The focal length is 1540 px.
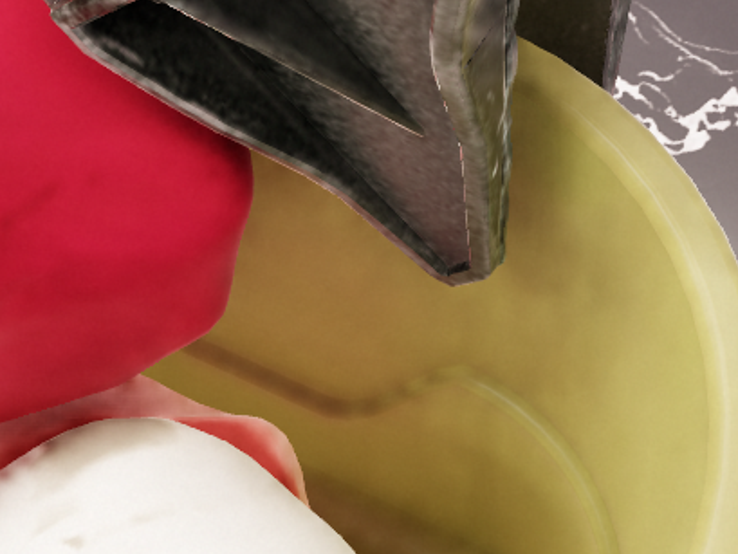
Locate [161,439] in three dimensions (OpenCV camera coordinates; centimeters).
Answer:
(-3.4, 2.7, 25.1)

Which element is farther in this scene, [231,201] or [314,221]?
[314,221]

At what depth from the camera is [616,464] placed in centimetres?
27.9

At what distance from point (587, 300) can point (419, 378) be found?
7.3cm

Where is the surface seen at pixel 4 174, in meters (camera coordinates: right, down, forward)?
(-0.055, -0.015, 0.228)

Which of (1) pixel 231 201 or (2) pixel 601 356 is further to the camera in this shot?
(2) pixel 601 356

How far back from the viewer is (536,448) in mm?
309

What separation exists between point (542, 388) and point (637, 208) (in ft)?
0.256

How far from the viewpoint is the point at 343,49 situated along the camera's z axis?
22.0 cm

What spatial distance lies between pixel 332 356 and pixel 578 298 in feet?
0.291

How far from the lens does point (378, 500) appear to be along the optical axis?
1.231 ft

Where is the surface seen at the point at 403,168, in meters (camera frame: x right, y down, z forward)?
(0.005, -0.017, 0.239)

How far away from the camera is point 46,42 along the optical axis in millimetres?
234

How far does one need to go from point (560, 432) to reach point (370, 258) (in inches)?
1.95

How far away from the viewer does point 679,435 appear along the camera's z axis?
0.756 feet

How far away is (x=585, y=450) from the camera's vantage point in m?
0.295

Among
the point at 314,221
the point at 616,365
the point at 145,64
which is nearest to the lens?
the point at 145,64

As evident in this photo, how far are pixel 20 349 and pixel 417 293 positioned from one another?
83mm

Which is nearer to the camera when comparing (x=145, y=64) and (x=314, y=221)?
(x=145, y=64)

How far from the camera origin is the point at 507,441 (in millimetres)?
318

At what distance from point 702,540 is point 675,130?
254mm

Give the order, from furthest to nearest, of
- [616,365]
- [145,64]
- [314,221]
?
[314,221] > [616,365] > [145,64]

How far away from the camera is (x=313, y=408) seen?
357 mm
